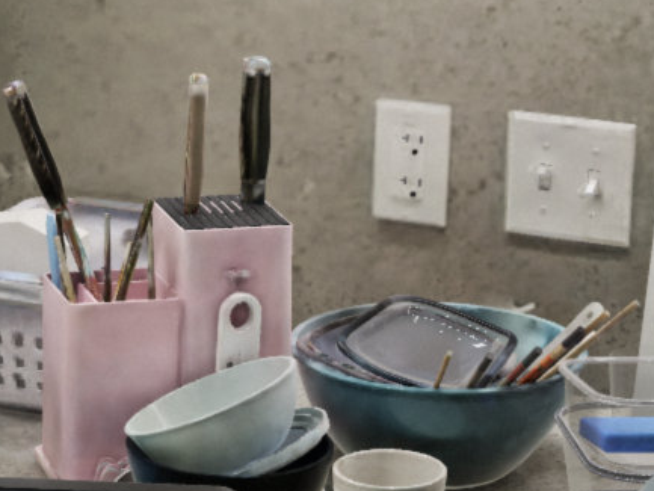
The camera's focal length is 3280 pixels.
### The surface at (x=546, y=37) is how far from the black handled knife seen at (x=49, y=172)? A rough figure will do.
51 centimeters

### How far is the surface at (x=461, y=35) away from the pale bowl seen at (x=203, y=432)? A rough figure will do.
59 centimeters

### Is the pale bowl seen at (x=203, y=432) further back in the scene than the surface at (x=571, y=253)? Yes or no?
no

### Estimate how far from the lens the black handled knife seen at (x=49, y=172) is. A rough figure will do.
279 centimeters

